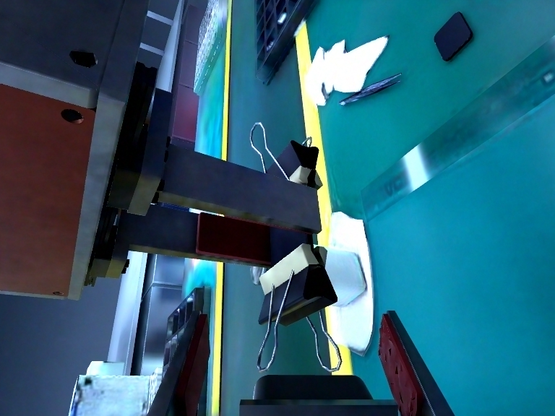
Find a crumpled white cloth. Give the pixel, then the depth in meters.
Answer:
[329, 66], 0.608 meters

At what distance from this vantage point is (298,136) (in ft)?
2.262

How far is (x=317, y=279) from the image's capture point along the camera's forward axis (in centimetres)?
16.2

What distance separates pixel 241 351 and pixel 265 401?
0.699 metres

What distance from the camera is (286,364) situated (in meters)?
0.562

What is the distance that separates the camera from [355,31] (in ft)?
1.885

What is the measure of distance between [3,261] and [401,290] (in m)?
0.339

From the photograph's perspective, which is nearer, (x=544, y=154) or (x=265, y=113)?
(x=544, y=154)

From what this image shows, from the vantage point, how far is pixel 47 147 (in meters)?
0.093

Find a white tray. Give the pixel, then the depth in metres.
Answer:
(208, 44), 1.551 metres

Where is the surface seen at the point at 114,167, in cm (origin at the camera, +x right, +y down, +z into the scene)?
(-5.0, -1.2, 11.4)

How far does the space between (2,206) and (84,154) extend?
42 millimetres

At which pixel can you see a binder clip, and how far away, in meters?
(300,274), 0.158 meters

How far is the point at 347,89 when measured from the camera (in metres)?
0.553

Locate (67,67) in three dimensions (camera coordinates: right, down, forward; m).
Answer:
(-0.044, -0.030, 0.079)

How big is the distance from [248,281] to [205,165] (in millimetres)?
632

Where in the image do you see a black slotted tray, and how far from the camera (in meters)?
(272,36), 0.855 meters

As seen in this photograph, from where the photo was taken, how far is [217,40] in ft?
4.691

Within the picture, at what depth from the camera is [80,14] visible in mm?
88

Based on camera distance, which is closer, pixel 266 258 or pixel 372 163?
pixel 266 258

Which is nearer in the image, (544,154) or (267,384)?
(267,384)

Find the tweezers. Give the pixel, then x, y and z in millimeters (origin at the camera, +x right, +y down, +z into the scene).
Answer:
(378, 86), at (131, -159, 487)
